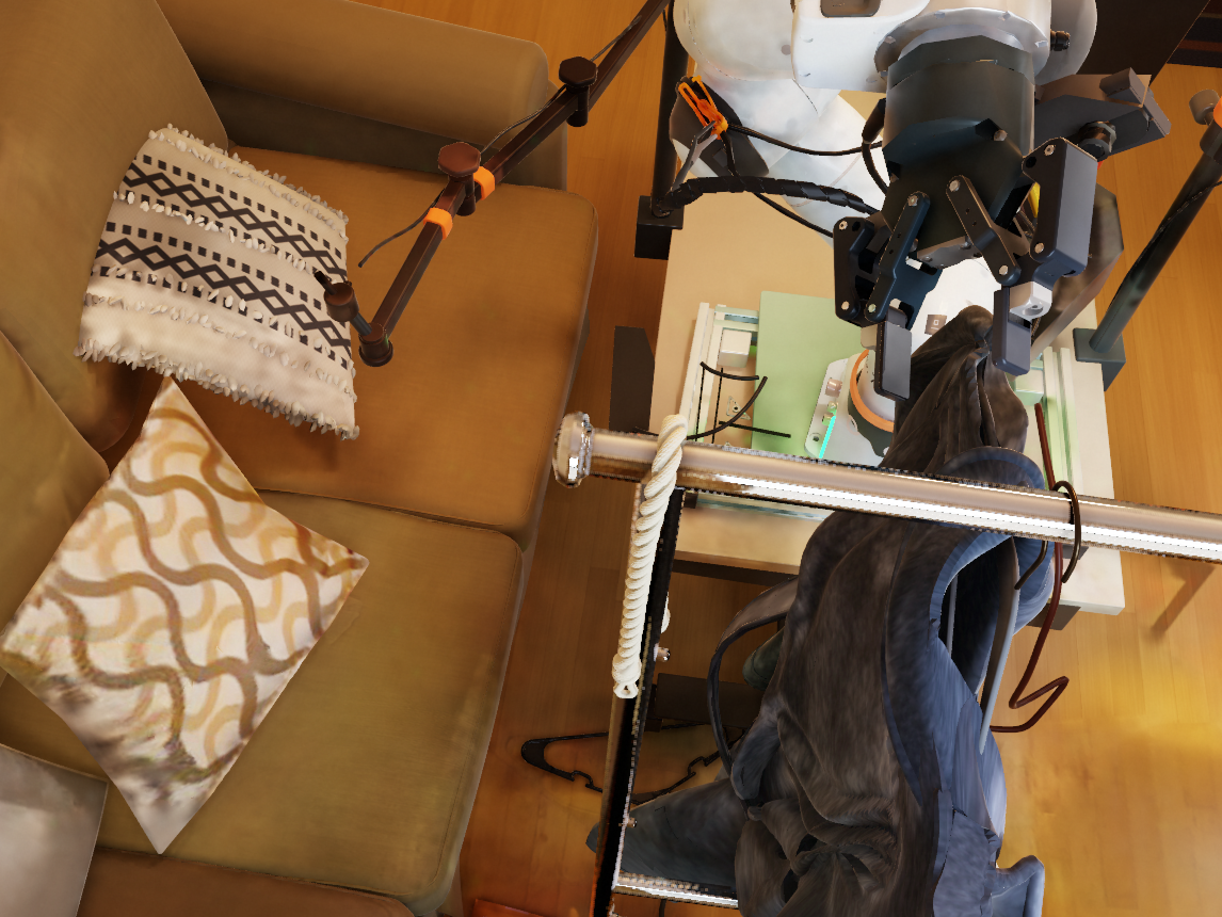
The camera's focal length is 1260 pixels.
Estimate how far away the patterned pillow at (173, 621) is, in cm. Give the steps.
Real size ≈ 34.0 cm
Edges: (60, 543), (279, 695)
Size in pixels = sqrt((279 - 60)^2 + (695 - 543)^2) = 267 px
Depth = focal length * real size / size in pixels = 1260 * 34.0 / 267 = 160.4 cm
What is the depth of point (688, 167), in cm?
99.9
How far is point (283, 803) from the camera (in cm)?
167.0
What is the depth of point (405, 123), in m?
2.183
